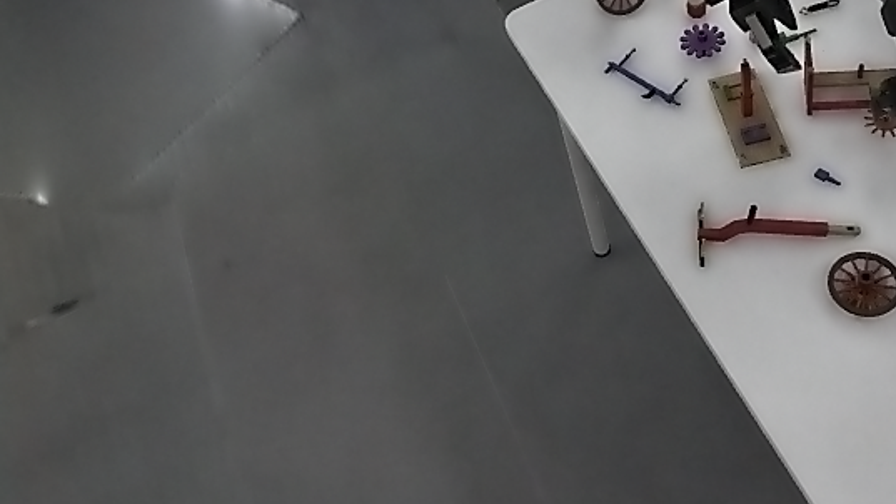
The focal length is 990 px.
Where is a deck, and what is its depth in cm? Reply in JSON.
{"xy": [756, 129], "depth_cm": 159.8}
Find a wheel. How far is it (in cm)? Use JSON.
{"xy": [865, 292], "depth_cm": 136.7}
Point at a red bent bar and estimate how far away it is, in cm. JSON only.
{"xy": [721, 232], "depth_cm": 147.9}
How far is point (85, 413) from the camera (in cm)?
244.2
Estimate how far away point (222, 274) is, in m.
2.63
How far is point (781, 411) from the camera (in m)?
1.31
